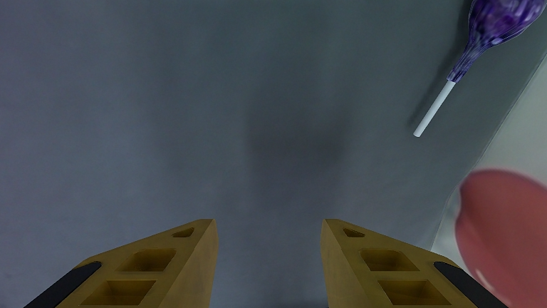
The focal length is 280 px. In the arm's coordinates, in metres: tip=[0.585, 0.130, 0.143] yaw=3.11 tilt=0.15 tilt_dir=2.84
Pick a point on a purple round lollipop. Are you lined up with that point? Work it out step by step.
Purple round lollipop: pixel (492, 30)
Spot straight below the gripper: (252, 134)
Error right in the image ≈ 0.101 m
Error up in the image ≈ 0.053 m
Image right, in the arm's axes = (cos(yaw), sin(yaw)) = (cos(3.11), sin(3.11)) = (-1.000, 0.032)
Image up, in the arm's axes = (-sin(yaw), cos(yaw)) = (-0.032, -1.000)
Move = error right × image right + error up × image up = 0.101 × (-1.000, 0.032) + 0.053 × (-0.032, -1.000) = (-0.103, -0.050) m
New position = tip + move = (0.585, 0.130) + (-0.103, -0.050) = (0.482, 0.080) m
Length of the move = √((-0.103)² + (-0.050)²) = 0.114 m
Lined up (within 0.02 m)? 0.114 ≥ 0.02, so no
